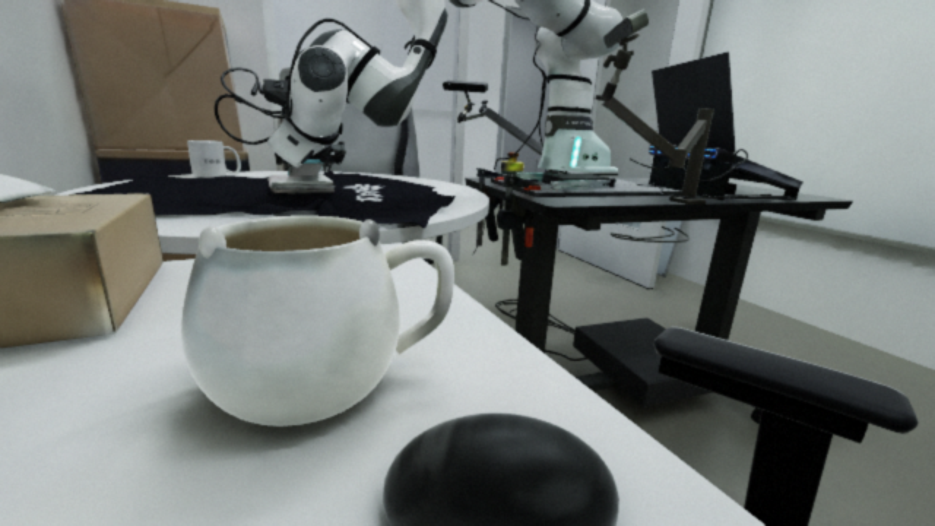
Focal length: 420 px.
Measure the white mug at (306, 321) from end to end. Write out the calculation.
True size: about 14.4 cm
Opposite edges: (181, 321), (442, 321)
Size in pixels = 442 - 181 = 261 px
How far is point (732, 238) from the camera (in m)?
1.48
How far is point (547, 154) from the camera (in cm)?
113.5
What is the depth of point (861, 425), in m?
0.39
